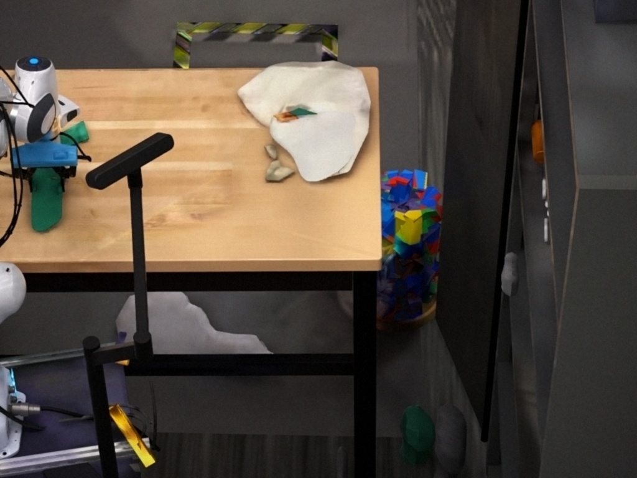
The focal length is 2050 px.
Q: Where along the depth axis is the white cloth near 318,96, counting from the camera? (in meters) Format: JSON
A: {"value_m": 4.52}
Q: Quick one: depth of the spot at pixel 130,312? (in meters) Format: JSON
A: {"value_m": 5.42}
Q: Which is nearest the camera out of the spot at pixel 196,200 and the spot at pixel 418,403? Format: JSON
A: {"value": "spot at pixel 196,200"}
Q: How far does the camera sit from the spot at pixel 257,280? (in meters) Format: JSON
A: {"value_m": 4.31}
